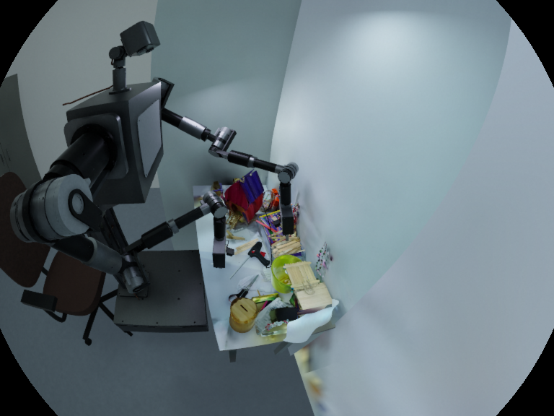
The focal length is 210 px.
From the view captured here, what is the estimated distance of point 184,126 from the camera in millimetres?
796

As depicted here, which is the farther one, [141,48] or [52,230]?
[141,48]

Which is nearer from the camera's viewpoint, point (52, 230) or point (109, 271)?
point (52, 230)

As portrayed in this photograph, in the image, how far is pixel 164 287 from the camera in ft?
3.287

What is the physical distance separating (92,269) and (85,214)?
1.056 meters

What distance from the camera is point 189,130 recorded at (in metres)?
0.809

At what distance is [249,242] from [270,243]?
11.5cm

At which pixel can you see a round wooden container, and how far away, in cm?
(240, 313), 59.6 cm

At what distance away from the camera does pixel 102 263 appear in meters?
0.350

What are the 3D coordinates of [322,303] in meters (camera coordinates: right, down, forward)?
(0.162, 0.343, 0.682)

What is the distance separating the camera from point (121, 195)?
1.483ft

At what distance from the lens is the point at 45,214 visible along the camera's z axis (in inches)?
5.68

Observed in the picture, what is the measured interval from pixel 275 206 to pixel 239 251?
340 millimetres

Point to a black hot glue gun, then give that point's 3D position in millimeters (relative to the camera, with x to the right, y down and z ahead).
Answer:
(254,253), at (-97, 200, 903)

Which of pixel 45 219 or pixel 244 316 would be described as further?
pixel 244 316

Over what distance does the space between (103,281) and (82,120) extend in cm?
100.9

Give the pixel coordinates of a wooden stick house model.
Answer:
[317,300]

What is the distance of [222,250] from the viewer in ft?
2.258

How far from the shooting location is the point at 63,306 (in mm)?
590

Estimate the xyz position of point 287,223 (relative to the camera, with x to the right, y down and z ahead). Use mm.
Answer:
(39, 58, 775)
